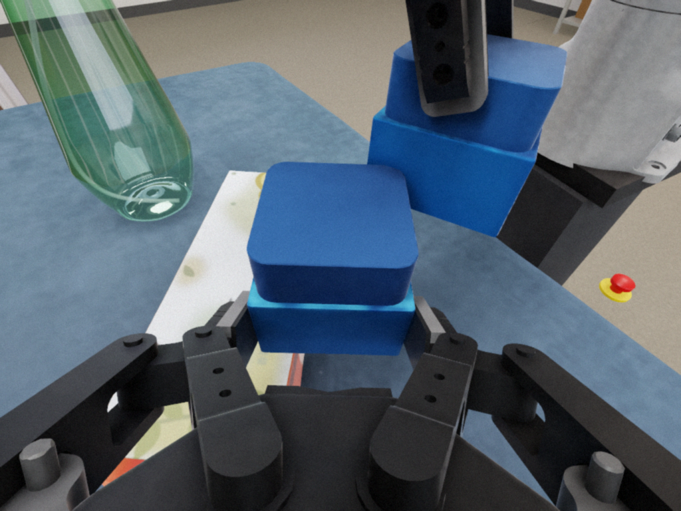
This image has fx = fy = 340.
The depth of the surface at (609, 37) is 312 mm.
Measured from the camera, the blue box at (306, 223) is 125 mm away.
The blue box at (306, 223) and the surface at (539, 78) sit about 93 mm from each other.
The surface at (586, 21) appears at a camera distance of 333 mm.
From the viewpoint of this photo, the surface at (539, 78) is 116 mm away.
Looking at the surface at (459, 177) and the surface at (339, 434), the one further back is the surface at (459, 177).
